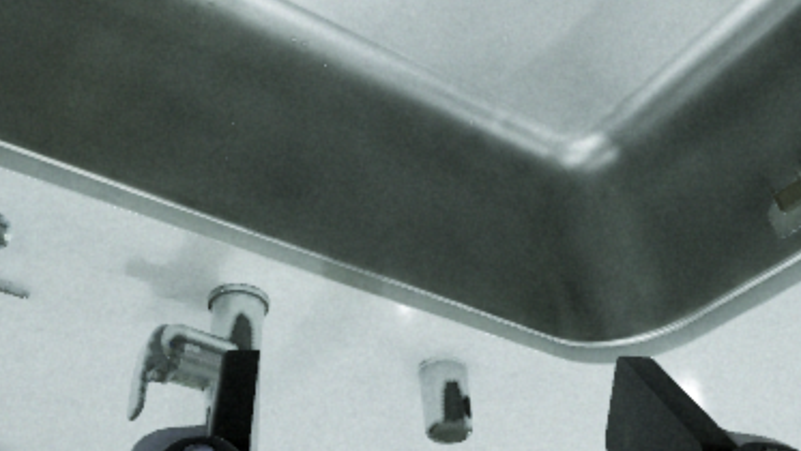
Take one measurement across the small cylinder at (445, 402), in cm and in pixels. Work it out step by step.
Physical span ≈ 7.2 cm
Edges: (442, 361), (449, 444)
Span in the image = √((449 - 442)² + (444 - 361)²) = 83 px
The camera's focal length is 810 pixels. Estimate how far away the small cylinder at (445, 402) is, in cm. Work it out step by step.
Depth = focal length × physical span / span in the image = 810 × 7.2 / 83 = 70.3 cm
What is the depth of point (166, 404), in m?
0.795
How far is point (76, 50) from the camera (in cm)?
62.2
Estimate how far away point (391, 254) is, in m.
0.686
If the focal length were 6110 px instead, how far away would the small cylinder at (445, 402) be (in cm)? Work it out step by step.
Depth = focal length × physical span / span in the image = 6110 × 7.2 / 83 = 530.0 cm
